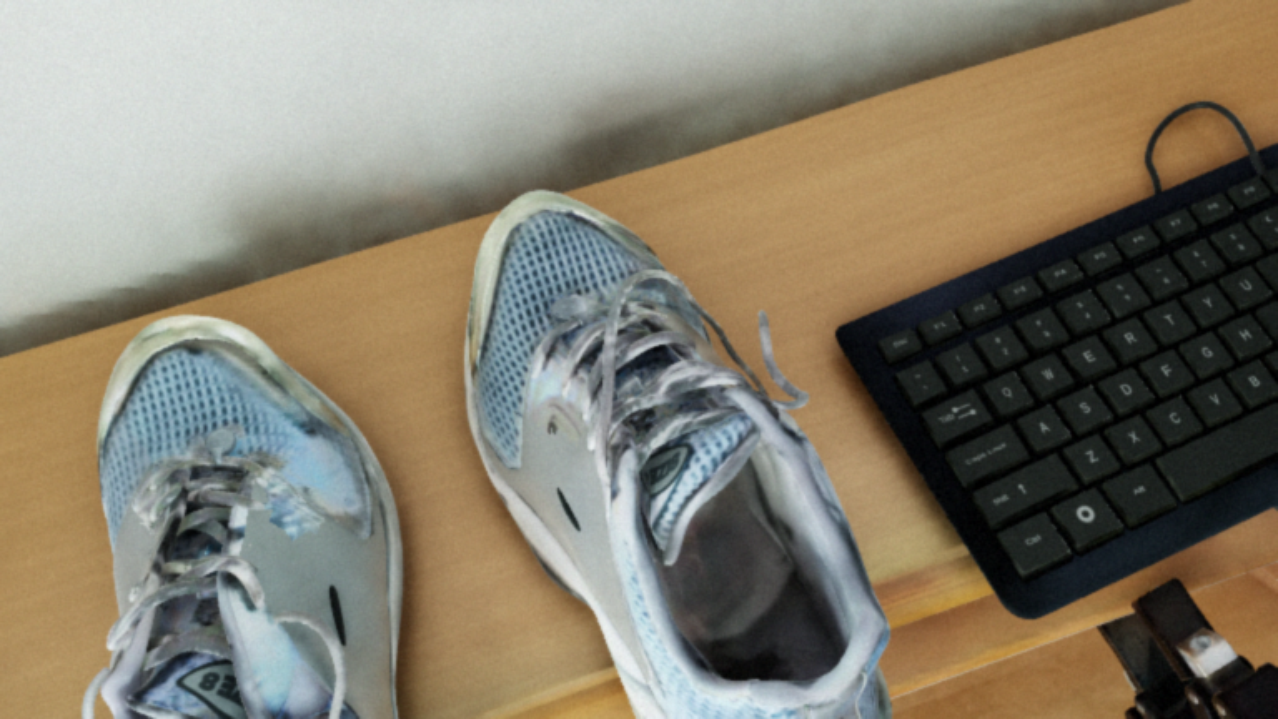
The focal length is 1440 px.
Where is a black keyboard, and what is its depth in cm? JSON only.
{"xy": [1090, 416], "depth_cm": 57.3}
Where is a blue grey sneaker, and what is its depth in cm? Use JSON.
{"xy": [579, 423], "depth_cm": 51.2}
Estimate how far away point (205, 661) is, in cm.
45.5
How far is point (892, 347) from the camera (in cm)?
58.6
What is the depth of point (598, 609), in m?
0.524
